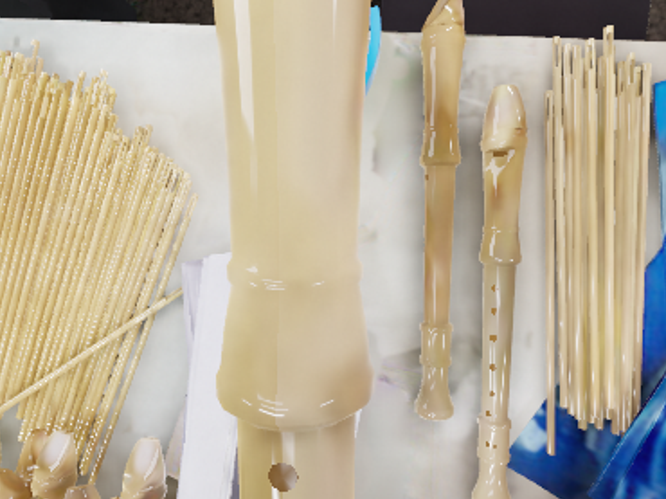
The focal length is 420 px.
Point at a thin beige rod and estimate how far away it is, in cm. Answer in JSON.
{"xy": [623, 335], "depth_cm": 31.6}
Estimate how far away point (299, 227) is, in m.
0.068
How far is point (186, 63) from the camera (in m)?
0.348
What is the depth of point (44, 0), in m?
0.734
